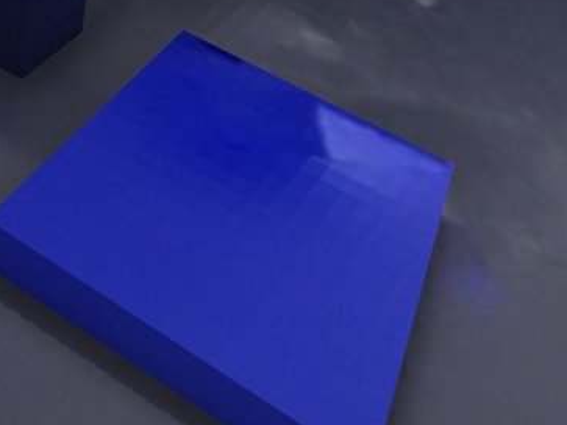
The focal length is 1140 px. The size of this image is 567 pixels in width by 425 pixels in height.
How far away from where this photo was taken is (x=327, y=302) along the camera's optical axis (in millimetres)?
138

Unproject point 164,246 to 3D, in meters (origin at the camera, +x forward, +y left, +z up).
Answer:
(0.139, 0.014, -0.004)

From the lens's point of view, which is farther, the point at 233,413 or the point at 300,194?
the point at 300,194

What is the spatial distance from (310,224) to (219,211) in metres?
0.012

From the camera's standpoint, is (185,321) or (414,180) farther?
(414,180)

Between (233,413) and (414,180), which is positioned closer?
(233,413)

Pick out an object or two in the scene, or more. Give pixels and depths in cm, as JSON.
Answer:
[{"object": "flat blue block", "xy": [231, 172], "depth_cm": 15.1}]

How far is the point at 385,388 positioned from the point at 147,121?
5.0 centimetres

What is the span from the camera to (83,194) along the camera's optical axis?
143mm

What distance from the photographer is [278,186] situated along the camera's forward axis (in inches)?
5.94

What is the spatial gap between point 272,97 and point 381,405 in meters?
0.053

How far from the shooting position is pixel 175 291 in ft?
0.442

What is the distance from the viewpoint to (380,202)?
15.3 centimetres

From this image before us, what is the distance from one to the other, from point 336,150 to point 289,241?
0.065 feet

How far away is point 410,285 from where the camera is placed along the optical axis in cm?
14.3

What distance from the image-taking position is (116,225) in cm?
14.0

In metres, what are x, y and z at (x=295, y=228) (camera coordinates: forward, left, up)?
(0.146, -0.002, -0.002)

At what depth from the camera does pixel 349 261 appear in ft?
0.472
